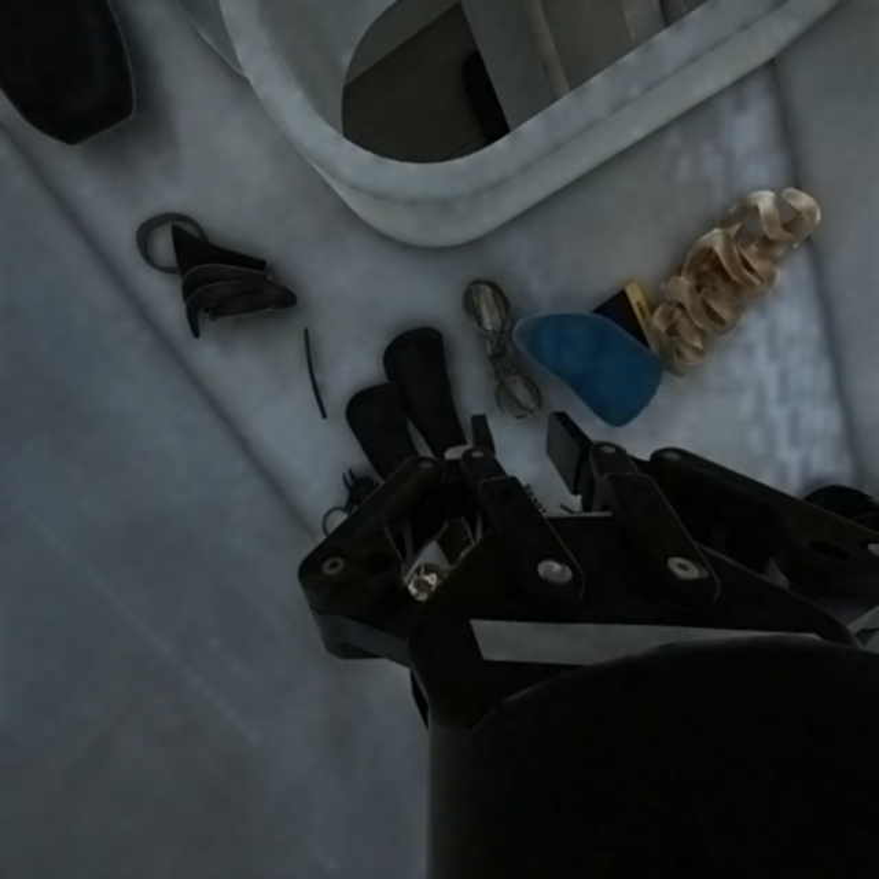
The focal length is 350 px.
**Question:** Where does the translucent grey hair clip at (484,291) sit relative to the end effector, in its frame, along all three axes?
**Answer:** Left 0.5 inches, up 2.3 inches, forward 1.8 inches

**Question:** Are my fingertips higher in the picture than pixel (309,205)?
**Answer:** No

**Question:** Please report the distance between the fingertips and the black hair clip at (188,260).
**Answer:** About 7.3 inches

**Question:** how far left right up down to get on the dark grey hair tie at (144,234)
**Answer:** Left 7.4 inches, up 3.4 inches

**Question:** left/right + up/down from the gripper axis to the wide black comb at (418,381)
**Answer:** Left 1.9 inches, up 0.5 inches

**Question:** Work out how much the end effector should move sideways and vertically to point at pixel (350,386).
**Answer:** Left 3.5 inches, up 0.3 inches

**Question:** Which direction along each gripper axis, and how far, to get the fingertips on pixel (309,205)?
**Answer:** Left 4.0 inches, up 3.9 inches, forward 2.3 inches

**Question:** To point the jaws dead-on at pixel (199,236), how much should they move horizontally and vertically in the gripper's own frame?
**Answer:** Left 6.3 inches, up 3.3 inches

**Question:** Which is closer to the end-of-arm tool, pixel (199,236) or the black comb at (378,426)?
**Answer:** The black comb at (378,426)

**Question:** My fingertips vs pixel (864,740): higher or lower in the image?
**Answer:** Higher

